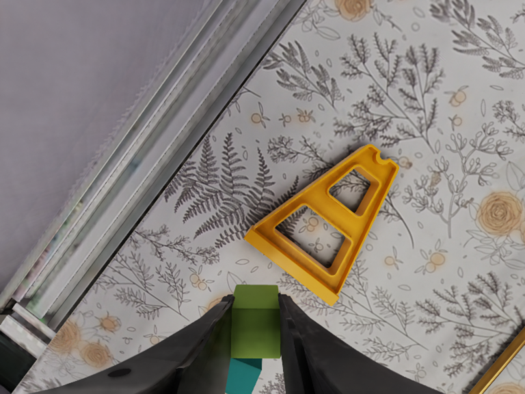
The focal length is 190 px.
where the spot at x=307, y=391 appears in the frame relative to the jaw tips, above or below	Below
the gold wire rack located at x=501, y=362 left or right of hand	Right
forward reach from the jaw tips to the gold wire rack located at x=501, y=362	0.5 inches
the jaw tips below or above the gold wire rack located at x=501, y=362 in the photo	Above
